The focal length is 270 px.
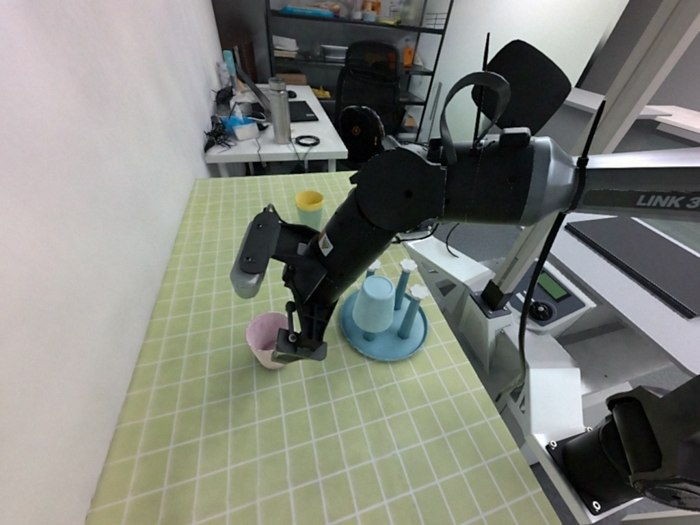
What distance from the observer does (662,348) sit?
491mm

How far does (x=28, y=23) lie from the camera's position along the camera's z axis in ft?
1.121

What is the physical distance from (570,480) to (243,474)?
44.9cm

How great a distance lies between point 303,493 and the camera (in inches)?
14.11

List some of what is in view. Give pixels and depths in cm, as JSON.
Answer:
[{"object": "steel flask", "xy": [279, 130], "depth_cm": 120.0}, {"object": "yellow cup", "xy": [310, 199], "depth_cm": 75.7}]

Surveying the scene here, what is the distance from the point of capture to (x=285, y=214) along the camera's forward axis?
82.7 cm

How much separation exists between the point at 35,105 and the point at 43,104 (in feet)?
0.051

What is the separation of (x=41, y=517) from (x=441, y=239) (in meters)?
2.069

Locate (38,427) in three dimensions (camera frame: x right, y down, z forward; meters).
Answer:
(-0.334, 0.177, 0.287)

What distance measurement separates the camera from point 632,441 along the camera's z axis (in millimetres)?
297

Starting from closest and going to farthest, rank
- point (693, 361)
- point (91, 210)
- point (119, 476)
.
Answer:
1. point (119, 476)
2. point (91, 210)
3. point (693, 361)

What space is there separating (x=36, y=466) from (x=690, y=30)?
80.4 centimetres

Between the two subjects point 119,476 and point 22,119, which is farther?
point 119,476

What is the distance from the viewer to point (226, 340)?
51.2cm

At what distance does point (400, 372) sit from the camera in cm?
48.8

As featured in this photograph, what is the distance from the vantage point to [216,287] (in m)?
0.604

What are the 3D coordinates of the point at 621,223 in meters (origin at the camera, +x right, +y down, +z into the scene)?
(0.775, -0.112, 0.765)

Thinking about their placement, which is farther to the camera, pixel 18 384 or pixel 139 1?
pixel 139 1
